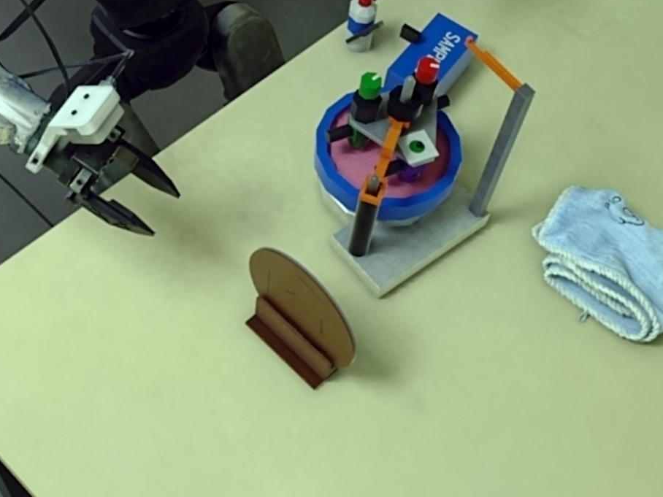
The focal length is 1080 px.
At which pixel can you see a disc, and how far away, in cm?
[265,270], 106.8 cm

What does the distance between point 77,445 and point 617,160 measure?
706mm

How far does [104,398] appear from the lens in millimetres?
1081

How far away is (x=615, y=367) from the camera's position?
1.158m

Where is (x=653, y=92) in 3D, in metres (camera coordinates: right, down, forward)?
(0.405, -0.196, 1.360)

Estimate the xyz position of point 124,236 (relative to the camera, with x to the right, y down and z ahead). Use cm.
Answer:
(-22.6, -1.3, 117.7)

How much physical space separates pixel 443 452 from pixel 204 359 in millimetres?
262

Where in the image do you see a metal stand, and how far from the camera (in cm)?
(407, 249), 117.7 cm

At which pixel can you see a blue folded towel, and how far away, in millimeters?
(610, 246), 1194 millimeters

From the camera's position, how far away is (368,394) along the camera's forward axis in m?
1.112

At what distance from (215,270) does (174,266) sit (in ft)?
0.145

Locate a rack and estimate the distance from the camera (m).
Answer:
(316, 371), 1.110 m

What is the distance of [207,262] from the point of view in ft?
3.844

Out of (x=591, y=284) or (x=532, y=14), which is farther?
(x=532, y=14)

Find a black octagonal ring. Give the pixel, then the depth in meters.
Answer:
[392, 103], 1.103 meters

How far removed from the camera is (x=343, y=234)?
117.9cm

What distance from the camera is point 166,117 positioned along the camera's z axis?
7.256 feet

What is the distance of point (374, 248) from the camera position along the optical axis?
3.851 ft

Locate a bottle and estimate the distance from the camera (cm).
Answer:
[366, 22], 129.5 cm

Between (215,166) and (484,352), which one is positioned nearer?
(484,352)

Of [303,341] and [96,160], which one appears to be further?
[303,341]

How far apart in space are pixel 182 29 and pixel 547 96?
47.0cm

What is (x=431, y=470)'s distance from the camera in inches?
42.43
